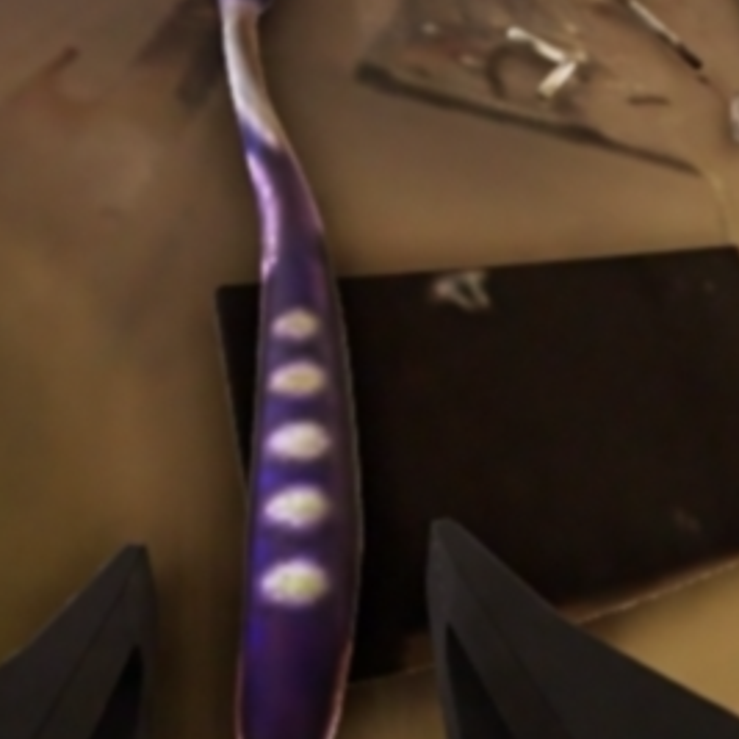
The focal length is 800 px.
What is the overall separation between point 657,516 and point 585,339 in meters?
0.04

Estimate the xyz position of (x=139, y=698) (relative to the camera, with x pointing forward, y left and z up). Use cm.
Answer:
(9.9, 2.9, -4.5)

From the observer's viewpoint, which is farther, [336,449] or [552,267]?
[552,267]

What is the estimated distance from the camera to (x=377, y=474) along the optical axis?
0.13 meters

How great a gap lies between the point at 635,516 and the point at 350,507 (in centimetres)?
5.6

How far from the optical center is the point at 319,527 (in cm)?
11.2

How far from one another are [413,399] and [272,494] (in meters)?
0.04

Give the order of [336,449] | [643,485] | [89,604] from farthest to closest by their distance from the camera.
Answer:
[643,485], [336,449], [89,604]

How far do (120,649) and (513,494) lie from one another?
72 millimetres

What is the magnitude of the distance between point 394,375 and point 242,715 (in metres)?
0.06

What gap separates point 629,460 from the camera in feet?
0.47

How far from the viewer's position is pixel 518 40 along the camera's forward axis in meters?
0.20

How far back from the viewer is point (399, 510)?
0.13 metres

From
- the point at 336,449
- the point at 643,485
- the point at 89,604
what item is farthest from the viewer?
the point at 643,485

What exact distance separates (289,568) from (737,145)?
17.1cm

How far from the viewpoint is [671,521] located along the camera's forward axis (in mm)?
140

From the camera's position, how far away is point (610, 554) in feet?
0.44

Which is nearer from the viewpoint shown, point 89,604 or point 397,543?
point 89,604

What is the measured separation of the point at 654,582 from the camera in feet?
0.44

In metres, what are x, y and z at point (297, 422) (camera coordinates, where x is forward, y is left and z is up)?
(0.119, 0.011, -0.008)

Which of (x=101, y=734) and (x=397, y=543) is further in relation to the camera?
(x=397, y=543)

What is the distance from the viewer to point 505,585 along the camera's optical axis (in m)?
0.09

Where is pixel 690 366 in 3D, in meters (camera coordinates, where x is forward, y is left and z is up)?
(0.157, -0.066, -0.001)
